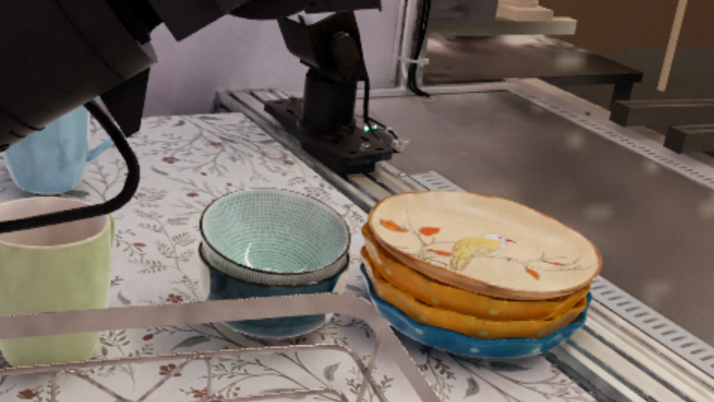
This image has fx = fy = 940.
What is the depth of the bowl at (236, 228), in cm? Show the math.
True size ~ 11.2 cm
Edge pixels: (201, 236), (351, 236)
Apparent size = 351 - 201 = 150 px
Distance from the camera = focal length * true size / apparent size = 940 * 11.2 / 150 = 70.2 cm
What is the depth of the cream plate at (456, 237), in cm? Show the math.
True size ~ 19.5 cm
Edge pixels: (369, 215), (598, 272)
Apparent size = sqrt((598 - 369)**2 + (272 - 215)**2) = 236 px
Distance from the camera = focal length * true size / apparent size = 940 * 19.5 / 236 = 77.7 cm
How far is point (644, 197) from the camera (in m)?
1.14
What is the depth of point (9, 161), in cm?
87.5
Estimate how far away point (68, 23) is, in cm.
27.6
